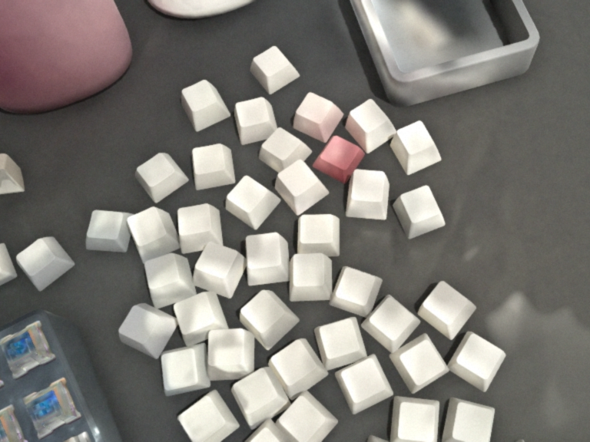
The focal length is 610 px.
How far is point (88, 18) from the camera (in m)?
0.263
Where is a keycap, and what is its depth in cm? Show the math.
Position in the image: (365, 377)
Edges: (353, 363), (373, 405)
Size in the image = sqrt((373 - 353)^2 + (405 - 363)^2) = 47 px
Physical size ≈ 1.9 cm
Distance from the camera = focal length * physical size / size in the image = 610 * 1.9 / 47 = 24.7 cm
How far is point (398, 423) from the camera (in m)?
0.235
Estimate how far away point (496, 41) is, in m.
0.309
